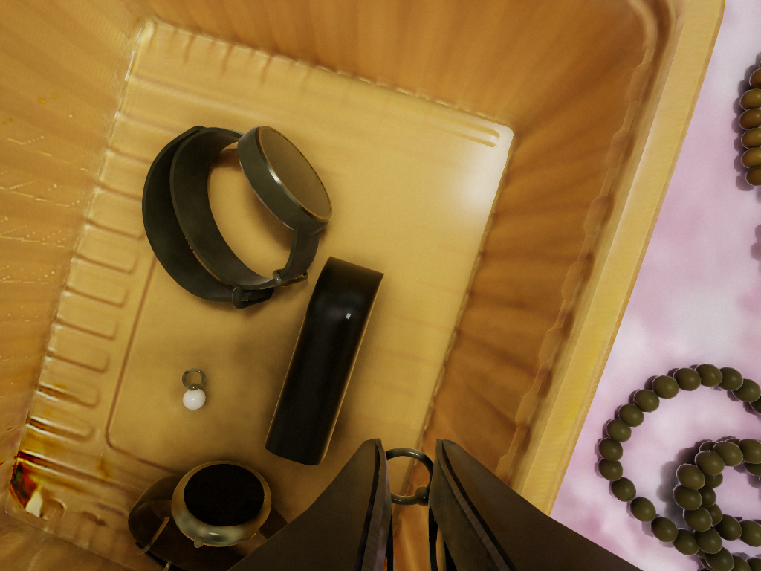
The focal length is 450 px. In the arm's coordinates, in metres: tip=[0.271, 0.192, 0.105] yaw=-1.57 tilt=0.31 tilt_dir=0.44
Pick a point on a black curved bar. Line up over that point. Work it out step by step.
Black curved bar: at (323, 381)
Spot straight below the gripper: (424, 378)
Gap right in the picture ≈ -0.033 m
Gap up in the picture ≈ 0.004 m
Picture right, in the arm's axes = (cos(yaw), sin(yaw)) = (cos(-1.57), sin(-1.57)) = (0.001, -1.000)
Picture up, in the arm's axes = (-sin(yaw), cos(yaw)) = (1.000, 0.001)
Move = gap right * picture right + gap up * picture up = -0.033 * (0.001, -1.000) + 0.004 * (1.000, 0.001) = (0.004, 0.033) m
New position = tip + move = (0.271, 0.192) + (0.004, 0.033) = (0.275, 0.225) m
Length of the move = sqrt(0.004^2 + 0.033^2) = 0.033 m
Lined up already (within 0.02 m)? 0.033 >= 0.02, so no
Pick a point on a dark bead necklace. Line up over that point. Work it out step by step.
Dark bead necklace: at (689, 495)
Spot straight below the gripper: (424, 378)
Gap right in the picture ≈ 0.094 m
Gap up in the picture ≈ -0.039 m
Picture right, in the arm's axes = (cos(yaw), sin(yaw)) = (cos(-1.57), sin(-1.57)) = (0.001, -1.000)
Picture up, in the arm's axes = (-sin(yaw), cos(yaw)) = (1.000, 0.001)
Move = gap right * picture right + gap up * picture up = 0.094 * (0.001, -1.000) + (-0.039) * (1.000, 0.001) = (-0.039, -0.094) m
New position = tip + move = (0.271, 0.192) + (-0.039, -0.094) = (0.232, 0.098) m
Length of the move = sqrt((-0.039)^2 + (-0.094)^2) = 0.102 m
Lined up already (within 0.02 m)? 0.102 >= 0.02, so no
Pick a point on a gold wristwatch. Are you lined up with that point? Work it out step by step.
Gold wristwatch: at (232, 517)
Spot straight below the gripper: (424, 378)
Gap right in the picture ≈ -0.065 m
Gap up in the picture ≈ -0.044 m
Picture right, in the arm's axes = (cos(yaw), sin(yaw)) = (cos(-1.57), sin(-1.57)) = (0.001, -1.000)
Picture up, in the arm's axes = (-sin(yaw), cos(yaw)) = (1.000, 0.001)
Move = gap right * picture right + gap up * picture up = -0.065 * (0.001, -1.000) + (-0.044) * (1.000, 0.001) = (-0.044, 0.065) m
New position = tip + move = (0.271, 0.192) + (-0.044, 0.065) = (0.227, 0.257) m
Length of the move = sqrt((-0.044)^2 + 0.065^2) = 0.078 m
Lined up (within 0.02 m)? 0.078 >= 0.02, so no
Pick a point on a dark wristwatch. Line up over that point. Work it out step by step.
Dark wristwatch: at (175, 201)
Spot straight below the gripper: (424, 378)
Gap right in the picture ≈ -0.085 m
Gap up in the picture ≈ 0.066 m
Picture right, in the arm's axes = (cos(yaw), sin(yaw)) = (cos(-1.57), sin(-1.57)) = (0.001, -1.000)
Picture up, in the arm's axes = (-sin(yaw), cos(yaw)) = (1.000, 0.001)
Move = gap right * picture right + gap up * picture up = -0.085 * (0.001, -1.000) + 0.066 * (1.000, 0.001) = (0.066, 0.085) m
New position = tip + move = (0.271, 0.192) + (0.066, 0.085) = (0.337, 0.277) m
Length of the move = sqrt(0.066^2 + 0.085^2) = 0.108 m
Lined up already (within 0.02 m)? 0.108 >= 0.02, so no
